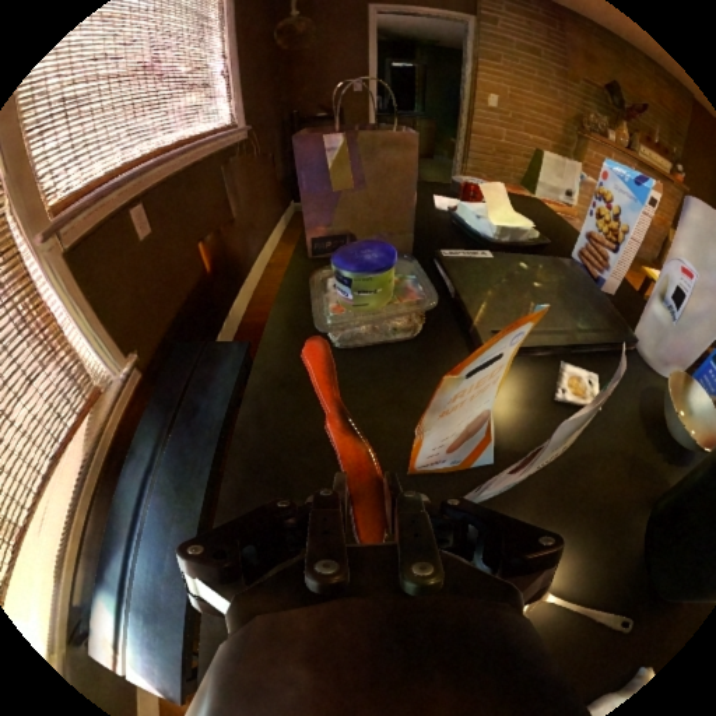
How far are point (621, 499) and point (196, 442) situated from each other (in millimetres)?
854

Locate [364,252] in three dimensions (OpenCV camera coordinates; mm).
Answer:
(8, -138, 377)

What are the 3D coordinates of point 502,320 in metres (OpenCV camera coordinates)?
(0.231, -0.059, 0.438)

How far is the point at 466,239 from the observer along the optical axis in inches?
26.88

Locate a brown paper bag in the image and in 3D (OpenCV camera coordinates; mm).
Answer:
[353,199], at (-9, -297, 507)

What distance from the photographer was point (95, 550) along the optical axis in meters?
0.471

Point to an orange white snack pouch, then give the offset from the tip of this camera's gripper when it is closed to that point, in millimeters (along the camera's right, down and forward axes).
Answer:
(464, 404), offset (80, -40, 59)

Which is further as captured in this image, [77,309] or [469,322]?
[77,309]

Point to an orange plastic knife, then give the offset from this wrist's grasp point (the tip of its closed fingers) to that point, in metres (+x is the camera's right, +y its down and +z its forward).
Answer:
(323, 368), offset (-0.030, -0.069, 0.057)

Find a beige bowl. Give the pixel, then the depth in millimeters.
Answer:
(690, 414), 297 millimeters

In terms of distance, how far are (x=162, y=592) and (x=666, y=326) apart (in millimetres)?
1131

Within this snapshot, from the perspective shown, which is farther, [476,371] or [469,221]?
[469,221]

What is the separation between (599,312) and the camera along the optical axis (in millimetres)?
463

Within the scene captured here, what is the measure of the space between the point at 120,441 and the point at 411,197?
996mm

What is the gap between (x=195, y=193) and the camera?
1.024m

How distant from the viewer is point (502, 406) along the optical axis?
14.28 inches

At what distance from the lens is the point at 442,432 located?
0.237 metres

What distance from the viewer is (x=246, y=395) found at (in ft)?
1.251

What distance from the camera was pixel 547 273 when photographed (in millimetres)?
547

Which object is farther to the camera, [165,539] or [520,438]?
[165,539]

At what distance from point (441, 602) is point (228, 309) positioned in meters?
1.646
